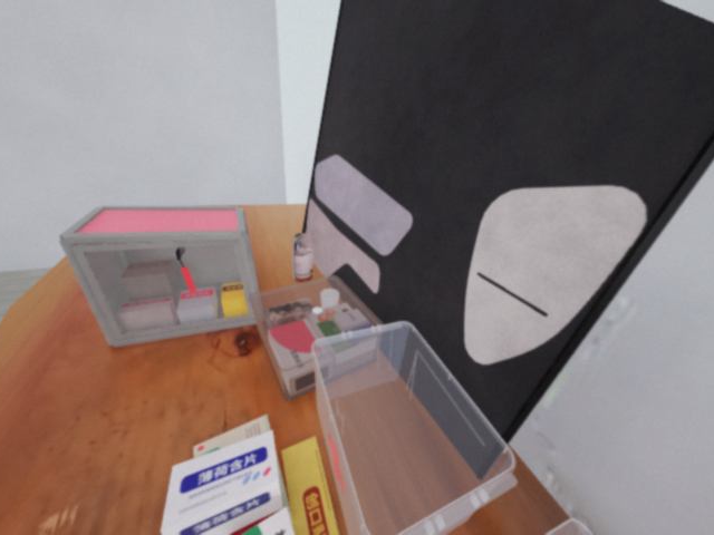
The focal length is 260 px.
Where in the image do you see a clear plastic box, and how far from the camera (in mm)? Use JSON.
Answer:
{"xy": [395, 478], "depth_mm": 398}

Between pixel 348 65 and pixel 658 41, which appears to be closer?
pixel 658 41

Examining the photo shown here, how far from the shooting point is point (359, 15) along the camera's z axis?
2.280ft

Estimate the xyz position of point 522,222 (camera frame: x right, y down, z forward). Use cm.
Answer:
(22.8, -6.3, 33.9)

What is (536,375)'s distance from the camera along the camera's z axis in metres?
0.326

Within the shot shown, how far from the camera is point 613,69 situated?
0.257 metres

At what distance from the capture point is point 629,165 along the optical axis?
0.246 metres

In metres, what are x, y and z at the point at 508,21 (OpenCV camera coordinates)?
(0.217, -0.350, 0.354)

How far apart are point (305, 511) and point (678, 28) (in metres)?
0.659

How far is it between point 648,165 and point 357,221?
0.554 metres

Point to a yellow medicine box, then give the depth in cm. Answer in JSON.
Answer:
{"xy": [314, 515], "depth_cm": 34.3}

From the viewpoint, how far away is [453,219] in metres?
0.438

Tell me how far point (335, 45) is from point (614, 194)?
2.919 feet

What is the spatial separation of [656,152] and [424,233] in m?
0.313

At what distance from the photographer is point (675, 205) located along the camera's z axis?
8.56 inches

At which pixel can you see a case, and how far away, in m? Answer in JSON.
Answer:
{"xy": [160, 294], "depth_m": 0.585}

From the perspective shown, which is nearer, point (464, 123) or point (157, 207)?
point (464, 123)

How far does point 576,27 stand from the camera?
0.285 metres

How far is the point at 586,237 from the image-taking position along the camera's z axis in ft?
0.912

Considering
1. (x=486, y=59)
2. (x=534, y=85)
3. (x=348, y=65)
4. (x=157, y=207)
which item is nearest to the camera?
(x=534, y=85)
